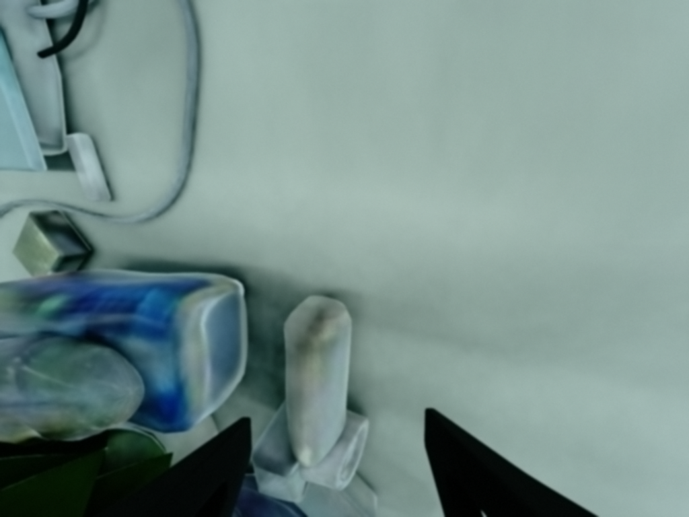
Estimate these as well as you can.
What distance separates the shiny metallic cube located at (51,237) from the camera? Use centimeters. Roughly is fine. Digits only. 17
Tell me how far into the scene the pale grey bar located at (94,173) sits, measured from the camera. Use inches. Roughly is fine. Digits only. 6
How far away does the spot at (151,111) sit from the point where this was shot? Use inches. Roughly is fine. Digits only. 5
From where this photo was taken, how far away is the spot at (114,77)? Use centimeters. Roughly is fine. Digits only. 13
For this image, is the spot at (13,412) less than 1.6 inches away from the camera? nope
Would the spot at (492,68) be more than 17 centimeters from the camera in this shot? nope
